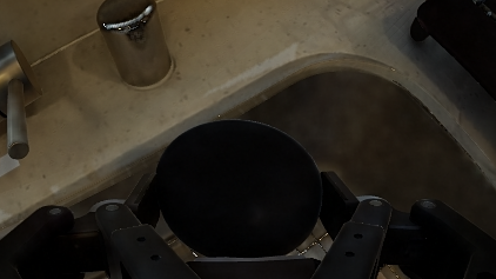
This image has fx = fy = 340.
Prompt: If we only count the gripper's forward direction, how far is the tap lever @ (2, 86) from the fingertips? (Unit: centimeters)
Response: About 2.6 centimeters.

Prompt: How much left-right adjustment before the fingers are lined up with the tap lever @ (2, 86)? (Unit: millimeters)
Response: Estimate: 142 millimeters left.

